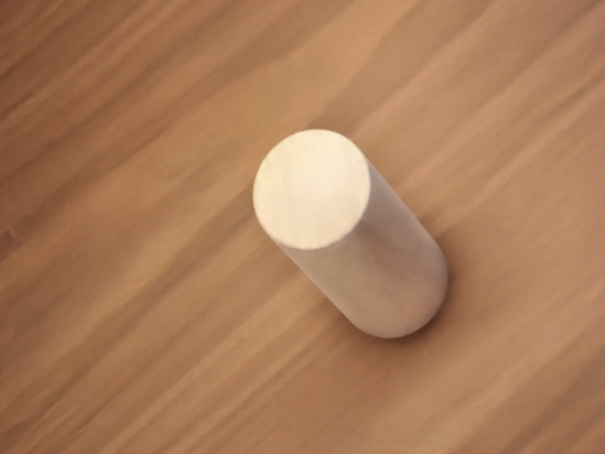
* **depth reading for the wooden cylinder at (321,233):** 68.3 centimeters
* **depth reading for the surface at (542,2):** 74.4 centimeters
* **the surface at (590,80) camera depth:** 73.4 centimeters
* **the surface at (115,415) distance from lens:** 75.8 centimeters
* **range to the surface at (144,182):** 77.2 centimeters
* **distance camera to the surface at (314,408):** 73.8 centimeters
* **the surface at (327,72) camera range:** 76.1 centimeters
